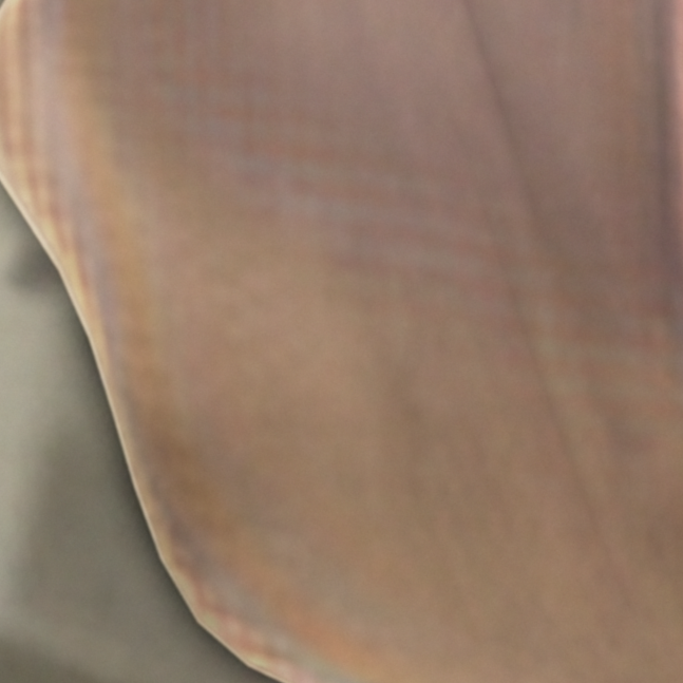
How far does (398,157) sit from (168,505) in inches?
1.14

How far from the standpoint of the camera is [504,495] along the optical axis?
0.261 ft

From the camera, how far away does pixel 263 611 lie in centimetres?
8.3

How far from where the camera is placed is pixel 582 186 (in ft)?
0.262

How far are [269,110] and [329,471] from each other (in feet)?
0.077

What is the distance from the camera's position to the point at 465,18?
79 mm

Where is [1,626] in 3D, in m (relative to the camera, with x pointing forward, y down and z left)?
(0.098, 0.022, 0.027)

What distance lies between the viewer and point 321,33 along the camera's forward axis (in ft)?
0.248

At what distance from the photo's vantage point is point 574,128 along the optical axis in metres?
0.080

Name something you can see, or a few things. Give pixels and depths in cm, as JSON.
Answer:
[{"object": "raw chicken", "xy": [309, 176], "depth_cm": 7.6}]

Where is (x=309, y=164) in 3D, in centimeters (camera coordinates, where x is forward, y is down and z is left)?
(7.6, -1.1, 0.2)

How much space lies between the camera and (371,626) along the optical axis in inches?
3.22

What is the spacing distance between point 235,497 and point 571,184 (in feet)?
0.101

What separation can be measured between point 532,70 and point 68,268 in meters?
0.036

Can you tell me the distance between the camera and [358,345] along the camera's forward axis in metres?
0.076
